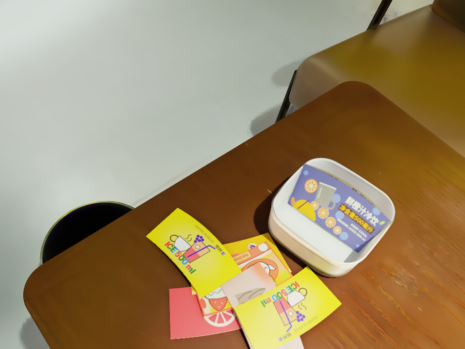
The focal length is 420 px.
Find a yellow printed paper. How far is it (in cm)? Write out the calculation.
Pixel: (262, 318)
Opposite edges: (275, 287), (301, 334)
Span in pixels = sqrt((301 - 275)**2 + (334 - 287)**2) = 54 px
Physical span ~ 5.9 cm
Depth = focal length * physical span / span in pixels = 420 * 5.9 / 54 = 45.9 cm
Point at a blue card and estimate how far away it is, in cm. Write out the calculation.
Pixel: (357, 213)
Opposite edges: (298, 179), (376, 234)
Span in pixels = sqrt((376 - 298)**2 + (234 - 179)**2) = 95 px
Physical span ~ 11.5 cm
Depth = focal length * physical span / span in pixels = 420 * 11.5 / 95 = 50.8 cm
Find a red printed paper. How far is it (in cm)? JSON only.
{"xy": [182, 304], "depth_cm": 47.9}
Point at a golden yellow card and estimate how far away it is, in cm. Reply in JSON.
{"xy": [234, 249], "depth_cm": 51.2}
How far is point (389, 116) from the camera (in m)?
0.637
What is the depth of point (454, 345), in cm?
46.9
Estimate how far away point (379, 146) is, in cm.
60.8
